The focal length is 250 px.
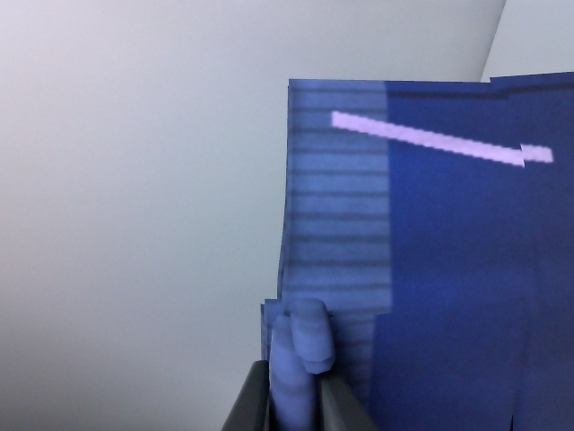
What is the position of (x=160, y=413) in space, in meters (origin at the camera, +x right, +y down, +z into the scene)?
(-0.671, 1.047, 1.290)

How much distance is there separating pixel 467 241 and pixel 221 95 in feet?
1.284

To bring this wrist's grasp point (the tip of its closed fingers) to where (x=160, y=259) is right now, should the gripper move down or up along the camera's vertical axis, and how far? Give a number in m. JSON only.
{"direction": "down", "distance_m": 0.051}

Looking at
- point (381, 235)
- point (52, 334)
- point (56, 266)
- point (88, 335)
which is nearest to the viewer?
point (381, 235)

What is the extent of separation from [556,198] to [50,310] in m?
0.834

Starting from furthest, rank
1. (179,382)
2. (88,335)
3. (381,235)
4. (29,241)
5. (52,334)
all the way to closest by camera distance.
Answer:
1. (179,382)
2. (88,335)
3. (52,334)
4. (29,241)
5. (381,235)

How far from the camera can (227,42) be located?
0.339m

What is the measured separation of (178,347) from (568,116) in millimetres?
1047

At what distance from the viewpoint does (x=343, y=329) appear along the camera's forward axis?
0.246ft

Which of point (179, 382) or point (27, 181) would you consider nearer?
point (27, 181)

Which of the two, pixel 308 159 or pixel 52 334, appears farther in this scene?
pixel 52 334

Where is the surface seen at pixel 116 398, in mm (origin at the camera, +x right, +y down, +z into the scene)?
(-705, 750, 994)

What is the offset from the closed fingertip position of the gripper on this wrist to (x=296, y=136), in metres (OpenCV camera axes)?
(0.001, -0.078, 0.004)

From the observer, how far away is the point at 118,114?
352 millimetres

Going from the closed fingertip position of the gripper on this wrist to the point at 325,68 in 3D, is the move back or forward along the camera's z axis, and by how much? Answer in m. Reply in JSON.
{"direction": "forward", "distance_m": 0.327}

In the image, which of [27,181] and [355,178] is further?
[27,181]

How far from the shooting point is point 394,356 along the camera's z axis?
0.262 feet

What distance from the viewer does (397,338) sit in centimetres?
7.9

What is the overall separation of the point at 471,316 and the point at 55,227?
59.6 cm

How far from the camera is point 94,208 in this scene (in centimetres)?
43.4

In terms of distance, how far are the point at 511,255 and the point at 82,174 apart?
20.28 inches

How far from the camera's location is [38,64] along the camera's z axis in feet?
0.955

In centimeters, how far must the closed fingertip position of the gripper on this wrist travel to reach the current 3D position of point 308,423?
2.1

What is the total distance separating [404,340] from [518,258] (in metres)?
0.045

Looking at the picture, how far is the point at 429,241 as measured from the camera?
80 millimetres

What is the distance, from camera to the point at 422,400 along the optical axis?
83mm

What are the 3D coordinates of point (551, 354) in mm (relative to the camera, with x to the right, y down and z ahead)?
(87, 45, 85)
